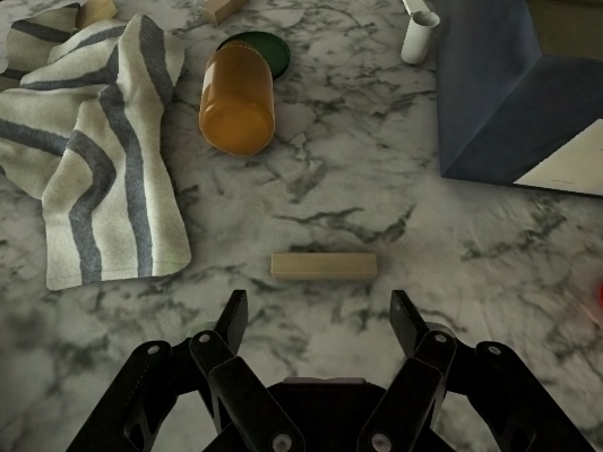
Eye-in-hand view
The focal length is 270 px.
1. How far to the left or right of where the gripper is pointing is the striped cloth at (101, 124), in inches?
7.3 inches to the left, more or less.
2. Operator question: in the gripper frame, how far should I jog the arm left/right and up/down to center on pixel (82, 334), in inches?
Move the gripper 6.7 inches to the left and 1.7 inches down.
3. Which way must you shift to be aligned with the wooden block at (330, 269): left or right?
right
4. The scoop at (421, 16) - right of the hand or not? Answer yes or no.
Yes.
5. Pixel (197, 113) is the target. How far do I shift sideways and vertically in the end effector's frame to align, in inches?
To center pixel (197, 113) on the tool axis, the gripper moves 4.7 inches to the left and 4.7 inches up.
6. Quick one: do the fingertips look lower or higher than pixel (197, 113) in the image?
In the image, the fingertips appear lower than pixel (197, 113).
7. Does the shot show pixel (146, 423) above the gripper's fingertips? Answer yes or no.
No.
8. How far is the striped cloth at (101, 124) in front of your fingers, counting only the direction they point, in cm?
Around 9.7 centimeters forward.
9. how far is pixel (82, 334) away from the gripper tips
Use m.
0.176 meters, roughly.
